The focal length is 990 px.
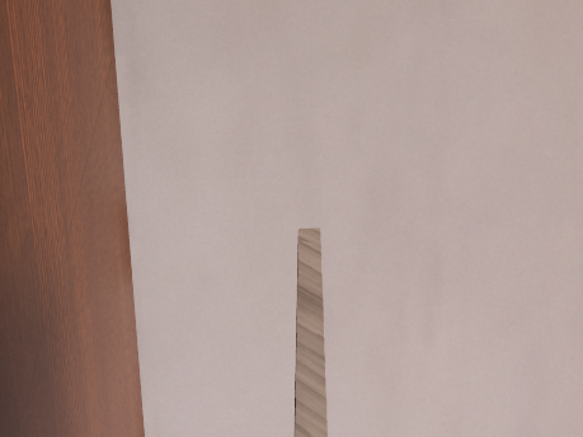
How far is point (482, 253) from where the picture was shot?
0.465 metres

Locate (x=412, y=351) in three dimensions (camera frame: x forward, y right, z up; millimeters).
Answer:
(483, 59, -65)

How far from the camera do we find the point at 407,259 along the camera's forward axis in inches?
18.36

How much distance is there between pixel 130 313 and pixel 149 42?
0.125 m

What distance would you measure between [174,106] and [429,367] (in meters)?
0.178

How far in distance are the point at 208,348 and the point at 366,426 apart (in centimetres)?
9.0

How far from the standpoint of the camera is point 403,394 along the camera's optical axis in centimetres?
49.1

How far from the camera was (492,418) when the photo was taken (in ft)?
1.623

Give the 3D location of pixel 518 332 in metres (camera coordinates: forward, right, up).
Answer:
(0.478, 0.111, -0.055)

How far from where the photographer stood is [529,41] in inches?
16.99

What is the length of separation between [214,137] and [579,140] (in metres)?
0.165

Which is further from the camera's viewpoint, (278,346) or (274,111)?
(278,346)

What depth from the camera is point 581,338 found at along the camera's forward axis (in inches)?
18.85

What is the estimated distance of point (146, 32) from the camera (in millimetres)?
433

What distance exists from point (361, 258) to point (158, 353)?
0.111 metres

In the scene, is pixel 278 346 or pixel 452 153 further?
pixel 278 346

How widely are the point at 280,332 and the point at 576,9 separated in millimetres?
201

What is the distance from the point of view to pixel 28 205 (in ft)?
0.980

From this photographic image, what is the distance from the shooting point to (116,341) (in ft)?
1.411

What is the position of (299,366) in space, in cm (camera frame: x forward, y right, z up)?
(12.3, 0.1, -1.8)
